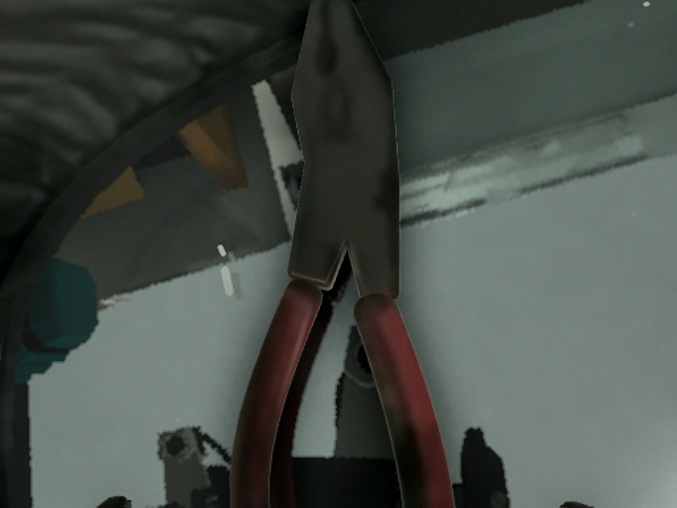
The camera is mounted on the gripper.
Checking: how far is the spot at pixel (68, 331) from my camera right now, in inches?
5.8 in.
How far does the red handled pliers seen at (327, 69) lie from the point of view of this shot, in inches?
5.3 in.
Report the point-to-point distance between the spot at pixel (16, 54) and the red handled pliers seen at (327, 69). [inches]
3.6 in.
From this vantage point, how far off is the spot at pixel (311, 233), in inches?
5.1 in.
How far are the spot at pixel (197, 237) and the spot at pixel (68, 331) from each other, in inches?
1.7 in.
From this vantage point, how far off is the spot at pixel (623, 470), in inches?
5.4 in.
